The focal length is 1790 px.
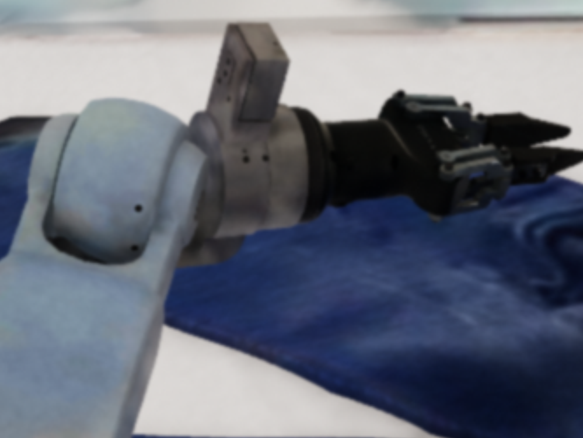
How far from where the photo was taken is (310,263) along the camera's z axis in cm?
130.3

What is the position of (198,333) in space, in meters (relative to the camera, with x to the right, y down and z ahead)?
(-0.069, 0.085, 1.324)

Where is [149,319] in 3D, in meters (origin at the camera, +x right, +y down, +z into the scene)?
(-0.077, 0.055, 0.974)

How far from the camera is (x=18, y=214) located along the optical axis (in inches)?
58.89

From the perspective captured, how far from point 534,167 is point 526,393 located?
0.147 metres

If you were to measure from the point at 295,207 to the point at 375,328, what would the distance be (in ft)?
0.691

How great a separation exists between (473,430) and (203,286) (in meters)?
0.281

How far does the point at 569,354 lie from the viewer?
3.756ft

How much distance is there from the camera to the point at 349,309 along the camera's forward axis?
1.258 metres

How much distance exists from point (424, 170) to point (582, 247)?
17.2 centimetres

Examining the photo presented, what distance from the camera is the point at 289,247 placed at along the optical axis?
1.323 m

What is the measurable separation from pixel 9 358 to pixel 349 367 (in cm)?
33.1

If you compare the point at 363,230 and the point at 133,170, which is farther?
the point at 363,230

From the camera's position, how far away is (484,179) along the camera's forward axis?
110.8 centimetres

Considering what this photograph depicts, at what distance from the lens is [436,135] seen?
1.107 metres

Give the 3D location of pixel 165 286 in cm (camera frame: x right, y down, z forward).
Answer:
(-7.1, 3.8, 100.8)

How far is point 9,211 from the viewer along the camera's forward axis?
4.935 ft

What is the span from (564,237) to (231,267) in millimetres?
266

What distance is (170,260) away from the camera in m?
1.007
